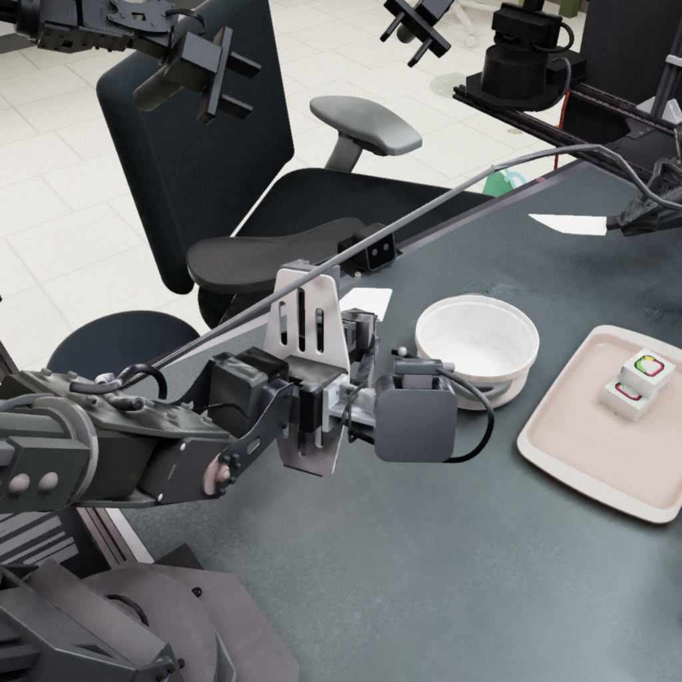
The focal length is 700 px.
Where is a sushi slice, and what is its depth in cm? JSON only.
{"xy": [635, 403], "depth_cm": 66.7}
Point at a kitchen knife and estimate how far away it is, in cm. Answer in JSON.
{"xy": [567, 225], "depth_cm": 79.3}
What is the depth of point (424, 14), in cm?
88.7
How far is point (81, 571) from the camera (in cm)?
56.9
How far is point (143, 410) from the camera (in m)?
0.337
